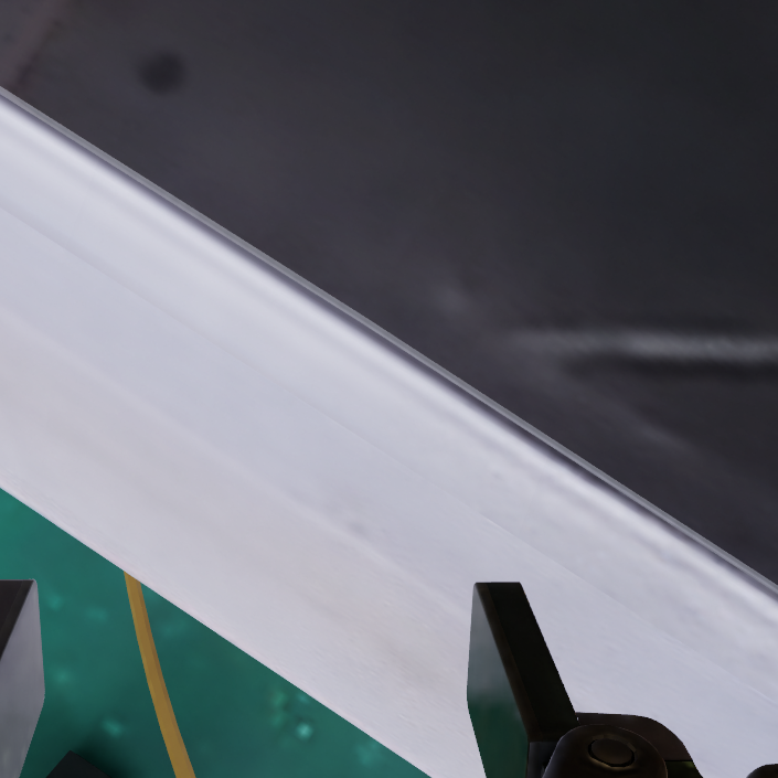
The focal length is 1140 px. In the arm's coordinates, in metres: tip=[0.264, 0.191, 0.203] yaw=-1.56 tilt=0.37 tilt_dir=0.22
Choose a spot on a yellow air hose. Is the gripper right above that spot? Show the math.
Yellow air hose: at (136, 596)
Where the gripper would land: (303, 530)
Offset right in the picture ≈ -0.105 m
Offset up in the picture ≈ -0.067 m
Picture right, in the arm's axes = (cos(yaw), sin(yaw)) = (cos(-1.56), sin(-1.56)) = (0.011, -1.000)
Picture up, in the arm's axes = (-sin(yaw), cos(yaw)) = (1.000, 0.011)
Move = offset right × picture right + offset up × picture up = -0.105 × (0.011, -1.000) + (-0.067) × (1.000, 0.011) = (-0.068, 0.104) m
Target = tip + move = (0.264, 0.191) + (-0.068, 0.104) = (0.196, 0.295) m
Length of the move = √((-0.068)² + 0.104²) = 0.124 m
Lined up (within 0.02 m)? 0.124 ≥ 0.02, so no
